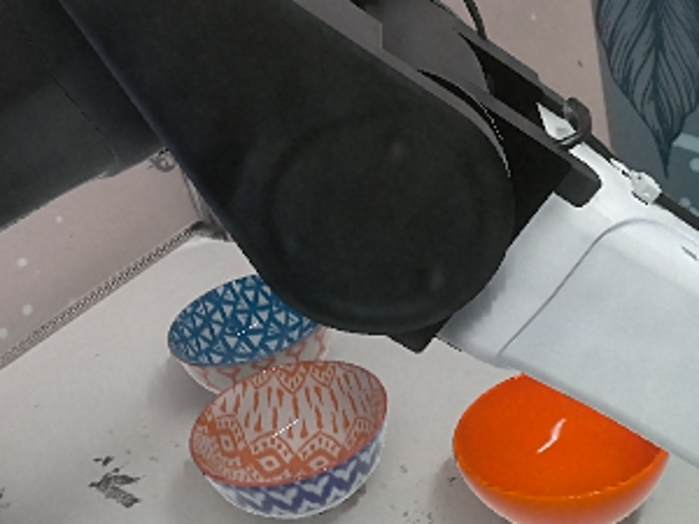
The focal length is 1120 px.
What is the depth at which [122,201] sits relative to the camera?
1.02 metres

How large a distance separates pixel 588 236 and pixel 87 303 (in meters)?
0.78

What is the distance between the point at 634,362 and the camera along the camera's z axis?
294mm

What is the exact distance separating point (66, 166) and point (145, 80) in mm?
42

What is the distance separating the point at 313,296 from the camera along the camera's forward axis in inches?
10.40

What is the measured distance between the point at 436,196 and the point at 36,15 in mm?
97

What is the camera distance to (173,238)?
3.482 feet

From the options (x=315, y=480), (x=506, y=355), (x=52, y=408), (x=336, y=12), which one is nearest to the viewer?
(x=336, y=12)

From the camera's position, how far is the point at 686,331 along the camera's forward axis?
0.29 metres

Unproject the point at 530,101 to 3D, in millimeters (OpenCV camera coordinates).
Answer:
(49, -44, 308)

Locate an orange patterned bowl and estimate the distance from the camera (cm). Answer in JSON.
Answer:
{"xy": [334, 420], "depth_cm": 68.5}

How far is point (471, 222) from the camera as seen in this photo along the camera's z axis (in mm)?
254

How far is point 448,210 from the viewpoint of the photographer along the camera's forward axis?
0.25m

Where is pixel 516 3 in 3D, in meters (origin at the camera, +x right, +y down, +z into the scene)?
(0.113, -0.174, 0.765)

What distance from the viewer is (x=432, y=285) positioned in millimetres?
262

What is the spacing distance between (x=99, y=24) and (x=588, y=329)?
14.1 cm

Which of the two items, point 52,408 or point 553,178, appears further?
point 52,408

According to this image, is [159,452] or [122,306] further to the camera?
[122,306]
